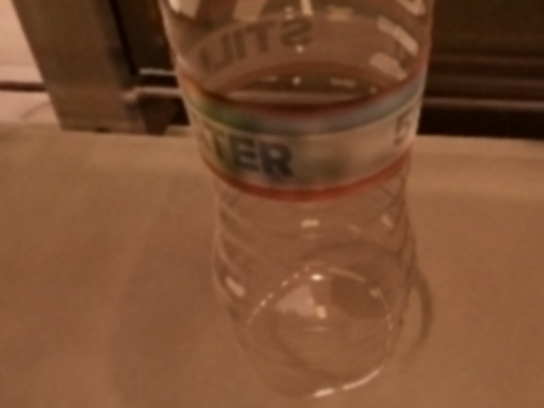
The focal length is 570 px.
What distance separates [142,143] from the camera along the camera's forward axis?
1.087ft

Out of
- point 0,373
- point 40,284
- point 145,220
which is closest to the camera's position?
point 0,373

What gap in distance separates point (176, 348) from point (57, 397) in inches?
1.70

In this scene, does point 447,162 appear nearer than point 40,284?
No

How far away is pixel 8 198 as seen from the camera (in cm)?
30.7

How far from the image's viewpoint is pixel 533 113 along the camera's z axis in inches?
30.02

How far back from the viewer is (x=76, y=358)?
234mm

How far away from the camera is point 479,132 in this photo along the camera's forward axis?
80.2 cm

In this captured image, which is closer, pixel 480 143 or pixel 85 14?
pixel 85 14

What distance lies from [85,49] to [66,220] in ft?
0.346

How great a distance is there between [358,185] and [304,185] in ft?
0.045

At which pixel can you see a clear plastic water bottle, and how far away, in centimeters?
(322,219), 14.4 centimeters

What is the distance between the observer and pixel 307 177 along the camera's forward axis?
132 millimetres

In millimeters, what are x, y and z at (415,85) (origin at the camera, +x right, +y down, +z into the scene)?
(33, -28, 128)

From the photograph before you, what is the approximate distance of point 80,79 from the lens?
0.350 meters

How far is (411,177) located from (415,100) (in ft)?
0.534

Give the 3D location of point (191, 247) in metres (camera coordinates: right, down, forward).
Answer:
(-0.036, 0.019, 0.270)

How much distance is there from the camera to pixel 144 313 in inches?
9.67
